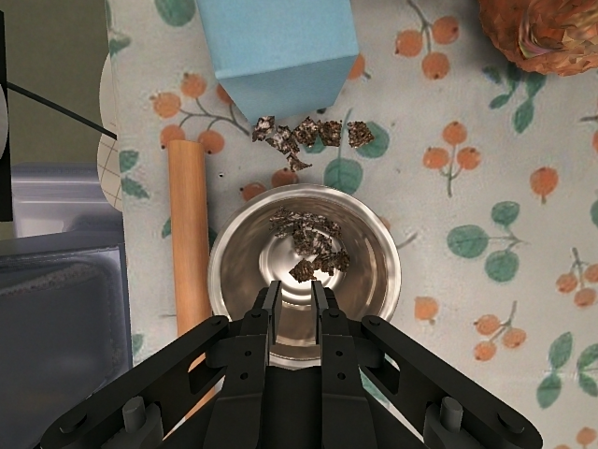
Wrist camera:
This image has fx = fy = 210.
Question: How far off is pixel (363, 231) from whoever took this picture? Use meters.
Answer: About 0.152 meters.

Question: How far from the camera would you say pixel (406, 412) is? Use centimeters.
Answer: About 7.9 centimeters.

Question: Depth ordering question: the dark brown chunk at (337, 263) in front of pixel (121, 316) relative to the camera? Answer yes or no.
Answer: Yes.

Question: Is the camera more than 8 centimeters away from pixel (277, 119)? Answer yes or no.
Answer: Yes.

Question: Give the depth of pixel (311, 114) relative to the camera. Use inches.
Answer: About 7.0 inches.

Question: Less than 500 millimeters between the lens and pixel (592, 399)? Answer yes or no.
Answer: Yes.

